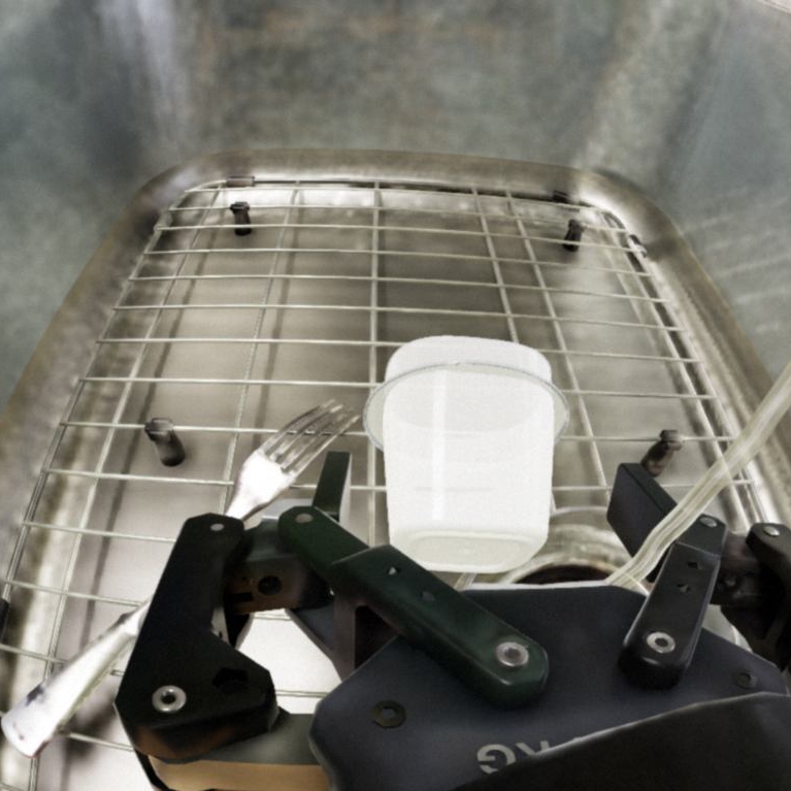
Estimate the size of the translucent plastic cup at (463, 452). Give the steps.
Physical size ~ 8.1 cm
Edges: (457, 572), (470, 337)
Apparent size = sqrt((470 - 457)**2 + (572 - 337)**2) = 235 px
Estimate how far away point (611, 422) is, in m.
0.269
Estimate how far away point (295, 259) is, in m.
0.335
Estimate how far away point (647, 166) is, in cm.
34.7
